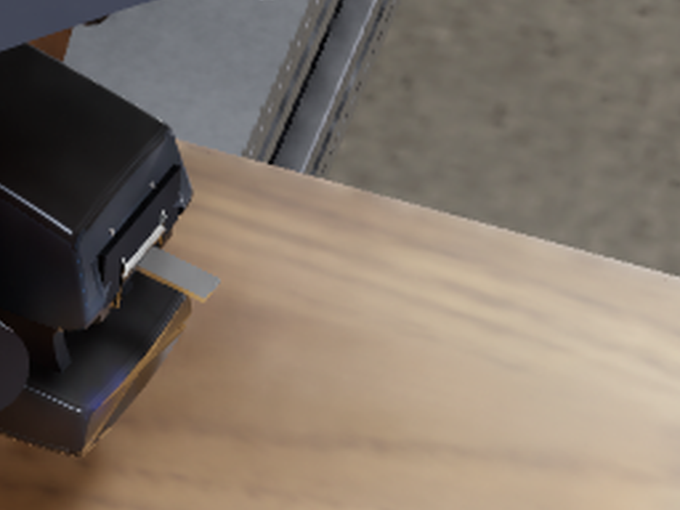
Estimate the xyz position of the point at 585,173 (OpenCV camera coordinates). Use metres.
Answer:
(0.109, -0.036, 1.914)

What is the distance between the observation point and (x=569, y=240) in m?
1.886

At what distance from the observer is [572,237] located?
1887mm

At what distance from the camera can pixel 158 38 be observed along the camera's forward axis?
4.544 feet

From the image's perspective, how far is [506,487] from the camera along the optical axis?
65.7 centimetres

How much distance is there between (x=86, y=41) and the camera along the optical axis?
1.382 metres

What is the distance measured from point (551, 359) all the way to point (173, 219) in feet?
0.286

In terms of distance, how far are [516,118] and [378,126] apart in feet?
0.206

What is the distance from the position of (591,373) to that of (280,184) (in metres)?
0.062

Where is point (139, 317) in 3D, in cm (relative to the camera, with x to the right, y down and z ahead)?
(-2.9, 0.9, 62.0)

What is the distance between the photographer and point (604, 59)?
196.3 centimetres

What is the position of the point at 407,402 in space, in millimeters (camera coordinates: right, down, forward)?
(10, 23, 668)

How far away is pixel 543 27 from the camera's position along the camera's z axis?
197.5 cm

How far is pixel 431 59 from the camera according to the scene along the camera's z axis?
6.416ft

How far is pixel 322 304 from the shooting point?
26.78 inches
